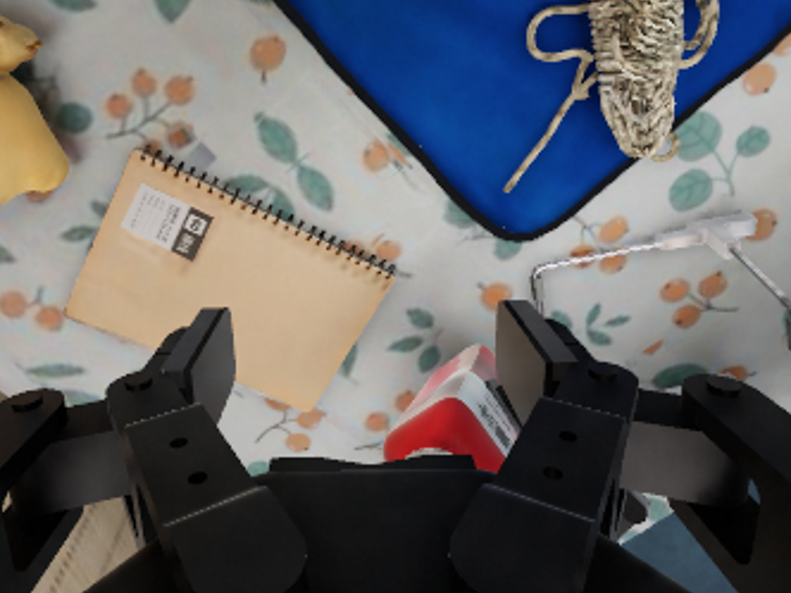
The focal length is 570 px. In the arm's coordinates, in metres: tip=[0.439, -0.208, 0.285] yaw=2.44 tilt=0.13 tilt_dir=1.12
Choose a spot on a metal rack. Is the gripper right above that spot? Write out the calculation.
Metal rack: pixel (739, 225)
Going straight down, the gripper lands at: (342, 133)
Error right in the picture ≈ 0.279 m
Error up in the picture ≈ -0.073 m
Picture right, in the arm's axes = (cos(yaw), sin(yaw)) = (cos(2.44), sin(2.44)) = (-0.764, 0.645)
Picture up, in the arm's axes = (-sin(yaw), cos(yaw)) = (-0.645, -0.764)
Move = error right × picture right + error up × picture up = 0.279 × (-0.764, 0.645) + (-0.073) × (-0.645, -0.764) = (-0.166, 0.236) m
New position = tip + move = (0.439, -0.208) + (-0.166, 0.236) = (0.273, 0.028) m
Length of the move = √((-0.166)² + 0.236²) = 0.289 m
Lined up (within 0.02 m)? 0.289 ≥ 0.02, so no
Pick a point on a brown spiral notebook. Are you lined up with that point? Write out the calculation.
Brown spiral notebook: pixel (284, 277)
Going straight down, the gripper lands at: (342, 133)
Error right in the picture ≈ -0.046 m
Error up in the picture ≈ -0.105 m
Picture right, in the arm's axes = (cos(yaw), sin(yaw)) = (cos(2.44), sin(2.44)) = (-0.764, 0.645)
Picture up, in the arm's axes = (-sin(yaw), cos(yaw)) = (-0.645, -0.764)
Move = error right × picture right + error up × picture up = -0.046 × (-0.764, 0.645) + (-0.105) × (-0.645, -0.764) = (0.103, 0.051) m
New position = tip + move = (0.439, -0.208) + (0.103, 0.051) = (0.542, -0.157) m
Length of the move = √(0.103² + 0.051²) = 0.115 m
Lined up (within 0.02 m)? 0.115 ≥ 0.02, so no
